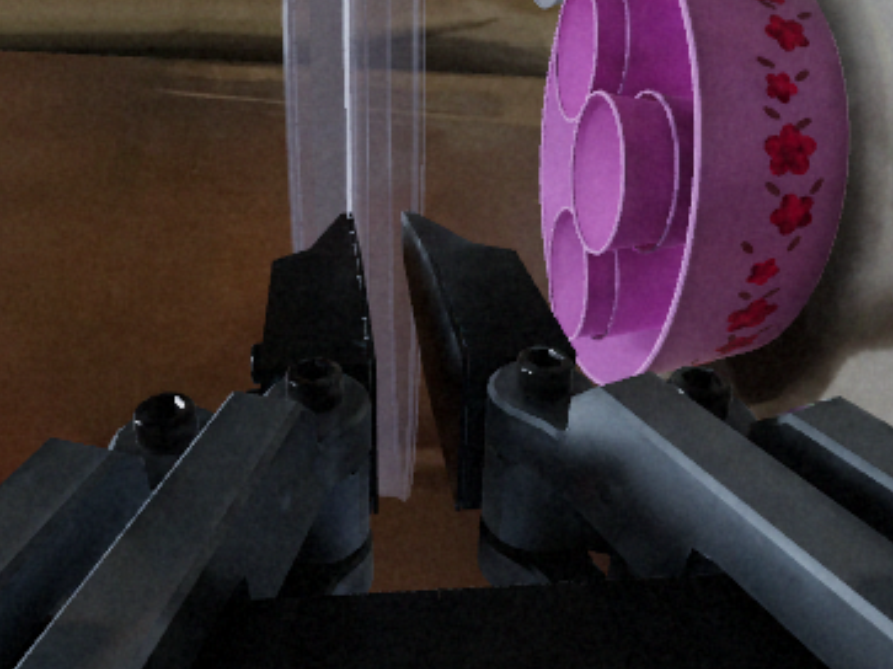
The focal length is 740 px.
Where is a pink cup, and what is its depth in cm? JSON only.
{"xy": [603, 158], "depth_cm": 39.6}
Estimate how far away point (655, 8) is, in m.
0.38
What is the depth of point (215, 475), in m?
0.05
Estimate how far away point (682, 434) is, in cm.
5.2
